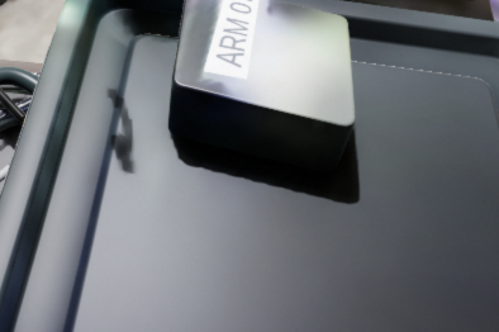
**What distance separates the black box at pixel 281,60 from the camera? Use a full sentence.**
In camera coordinates, the black box at pixel 281,60 has a depth of 0.461 meters.

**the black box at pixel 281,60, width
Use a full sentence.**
The width of the black box at pixel 281,60 is 0.117 meters.

